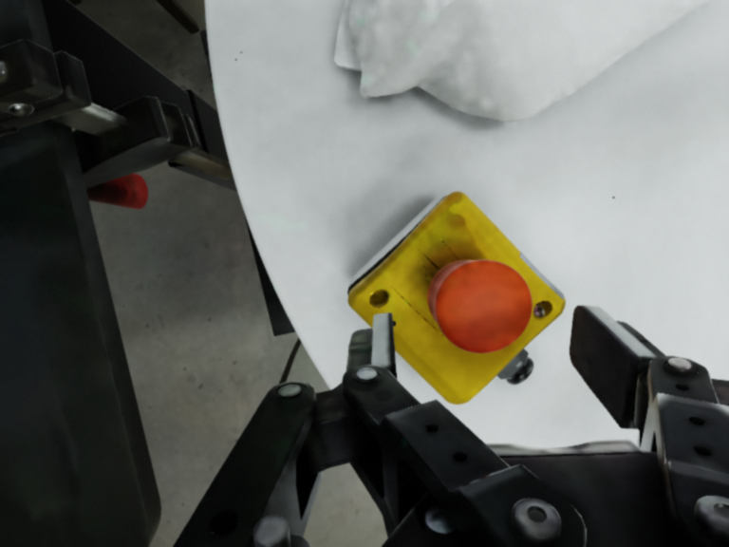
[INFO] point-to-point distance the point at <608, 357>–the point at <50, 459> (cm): 23.4
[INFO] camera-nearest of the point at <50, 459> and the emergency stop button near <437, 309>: emergency stop button near <437, 309>
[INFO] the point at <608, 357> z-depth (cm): 13.7
